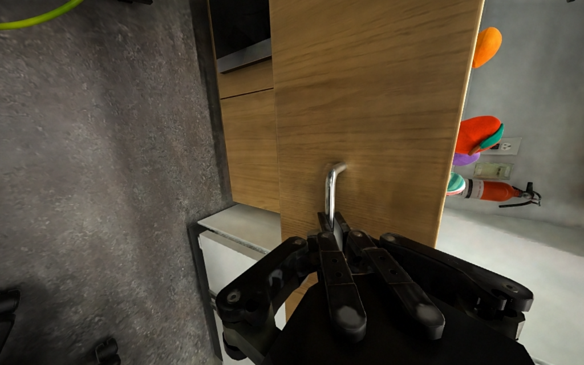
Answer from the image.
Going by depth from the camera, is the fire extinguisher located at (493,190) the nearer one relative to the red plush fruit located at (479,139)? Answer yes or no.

No.

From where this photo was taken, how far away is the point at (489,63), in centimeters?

Approximately 73.2 cm.

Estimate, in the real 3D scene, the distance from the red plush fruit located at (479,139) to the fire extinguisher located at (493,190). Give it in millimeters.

Approximately 608 mm.

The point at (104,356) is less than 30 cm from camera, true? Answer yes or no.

No.

